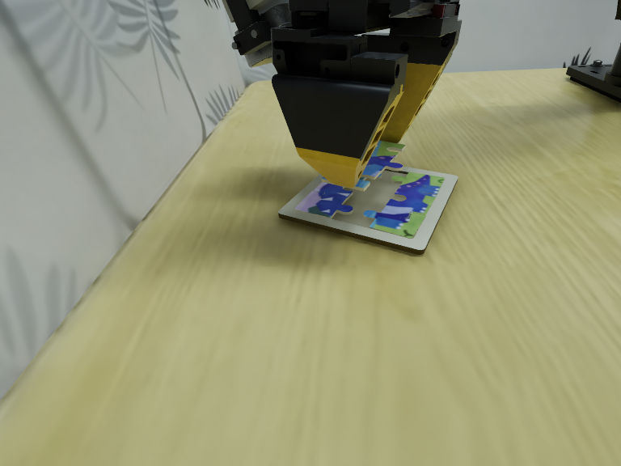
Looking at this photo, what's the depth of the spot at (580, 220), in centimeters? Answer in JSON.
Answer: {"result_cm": 24.3}
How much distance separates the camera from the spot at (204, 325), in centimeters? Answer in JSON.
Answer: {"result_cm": 18.3}
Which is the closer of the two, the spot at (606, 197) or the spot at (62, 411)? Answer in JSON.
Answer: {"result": "spot at (62, 411)"}
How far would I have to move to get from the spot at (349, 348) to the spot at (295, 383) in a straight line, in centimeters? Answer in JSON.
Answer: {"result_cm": 2.9}
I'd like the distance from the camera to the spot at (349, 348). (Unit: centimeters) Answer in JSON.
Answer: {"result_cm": 16.8}
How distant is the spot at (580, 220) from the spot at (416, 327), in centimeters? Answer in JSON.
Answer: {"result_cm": 15.1}
